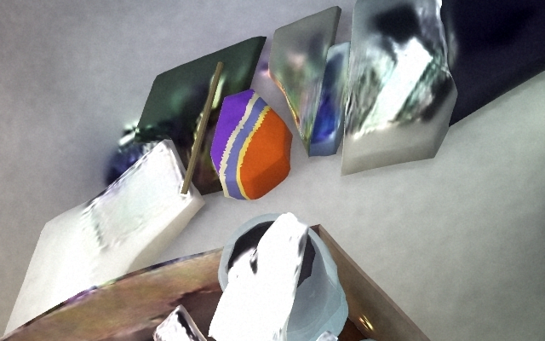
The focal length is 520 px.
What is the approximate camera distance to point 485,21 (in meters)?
1.327

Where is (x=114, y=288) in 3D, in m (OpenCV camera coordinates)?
(-0.223, 0.167, 0.740)

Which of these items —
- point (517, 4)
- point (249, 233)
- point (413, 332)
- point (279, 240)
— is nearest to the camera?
point (279, 240)

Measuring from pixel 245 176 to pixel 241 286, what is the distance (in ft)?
2.229

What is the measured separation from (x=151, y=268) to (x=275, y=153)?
1.913 ft

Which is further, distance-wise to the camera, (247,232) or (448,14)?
(448,14)

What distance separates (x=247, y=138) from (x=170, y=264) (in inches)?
23.00

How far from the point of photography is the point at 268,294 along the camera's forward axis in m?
0.535

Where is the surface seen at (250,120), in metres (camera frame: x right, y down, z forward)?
(-0.053, -0.123, 1.291)

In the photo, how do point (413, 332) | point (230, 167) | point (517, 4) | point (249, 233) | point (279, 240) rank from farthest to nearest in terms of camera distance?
point (517, 4) → point (230, 167) → point (413, 332) → point (249, 233) → point (279, 240)

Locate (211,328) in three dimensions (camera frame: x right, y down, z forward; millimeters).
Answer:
(-72, 186, 618)

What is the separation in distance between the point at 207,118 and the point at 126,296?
2.281ft

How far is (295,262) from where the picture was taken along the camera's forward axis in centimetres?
53.8

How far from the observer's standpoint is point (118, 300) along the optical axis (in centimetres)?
77.3

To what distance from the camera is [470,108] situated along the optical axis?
1268 millimetres

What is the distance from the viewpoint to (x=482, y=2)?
135.8cm

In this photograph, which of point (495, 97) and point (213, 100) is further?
point (213, 100)

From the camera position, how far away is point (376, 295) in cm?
75.0

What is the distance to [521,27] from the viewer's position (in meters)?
1.295

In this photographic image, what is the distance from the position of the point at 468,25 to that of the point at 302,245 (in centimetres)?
101.8

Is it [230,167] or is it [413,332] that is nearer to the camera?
[413,332]

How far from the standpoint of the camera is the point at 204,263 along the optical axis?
0.753 m

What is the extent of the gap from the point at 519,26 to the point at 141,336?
112.4 cm
